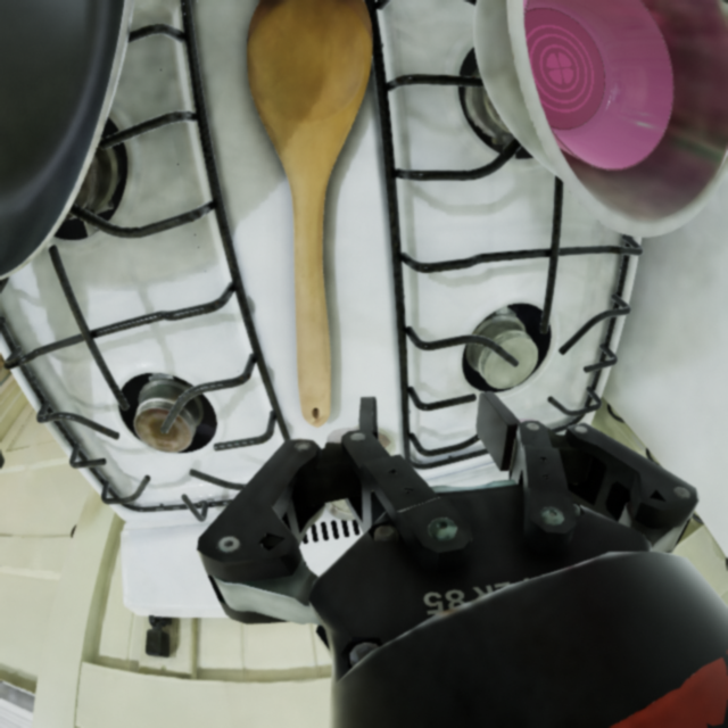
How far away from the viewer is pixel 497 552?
0.229 feet

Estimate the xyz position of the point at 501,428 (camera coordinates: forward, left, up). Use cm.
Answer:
(13.6, -5.5, -2.6)

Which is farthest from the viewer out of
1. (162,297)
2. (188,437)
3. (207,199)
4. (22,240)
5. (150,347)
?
(188,437)

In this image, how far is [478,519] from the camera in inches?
3.23

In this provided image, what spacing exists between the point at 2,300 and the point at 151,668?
420 millimetres

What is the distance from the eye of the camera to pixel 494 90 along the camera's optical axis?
0.12 m

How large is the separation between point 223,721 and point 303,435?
0.32m

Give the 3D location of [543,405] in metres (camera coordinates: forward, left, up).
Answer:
(0.387, -0.211, -0.049)

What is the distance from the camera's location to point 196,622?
324 millimetres

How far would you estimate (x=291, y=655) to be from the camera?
295mm

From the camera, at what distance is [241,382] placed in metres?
0.24

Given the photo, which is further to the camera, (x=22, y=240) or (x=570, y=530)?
(x=22, y=240)

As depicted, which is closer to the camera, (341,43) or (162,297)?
(341,43)

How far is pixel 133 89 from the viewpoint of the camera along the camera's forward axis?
15.5 cm

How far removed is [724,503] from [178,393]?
1.847ft

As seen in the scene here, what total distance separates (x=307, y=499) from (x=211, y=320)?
0.20 metres

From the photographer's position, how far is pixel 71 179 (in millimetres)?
121
